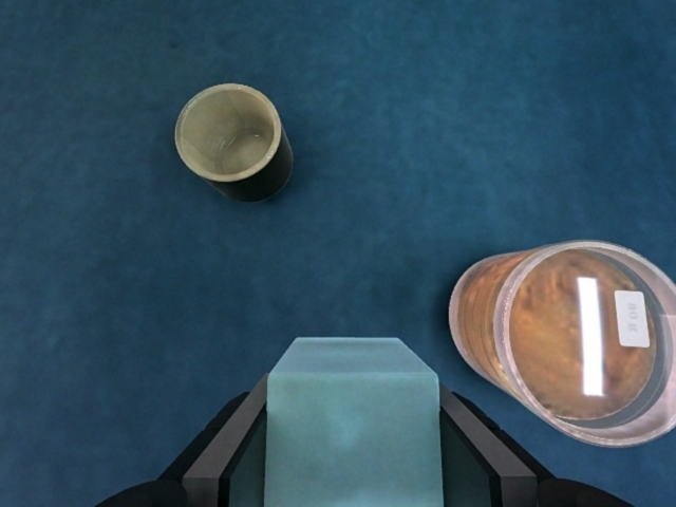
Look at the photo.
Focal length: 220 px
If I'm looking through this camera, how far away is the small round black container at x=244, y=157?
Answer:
The small round black container at x=244, y=157 sits about 147 mm away.
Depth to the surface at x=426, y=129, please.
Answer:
Estimated at 161 mm.
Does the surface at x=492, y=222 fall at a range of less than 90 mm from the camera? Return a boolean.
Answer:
False
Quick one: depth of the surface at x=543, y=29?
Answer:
Around 171 mm.
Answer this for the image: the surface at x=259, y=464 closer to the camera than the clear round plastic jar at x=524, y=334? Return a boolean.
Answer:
True
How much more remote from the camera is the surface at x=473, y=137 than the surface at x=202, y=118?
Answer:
32 mm behind.
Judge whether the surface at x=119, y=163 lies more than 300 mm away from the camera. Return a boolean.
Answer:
False
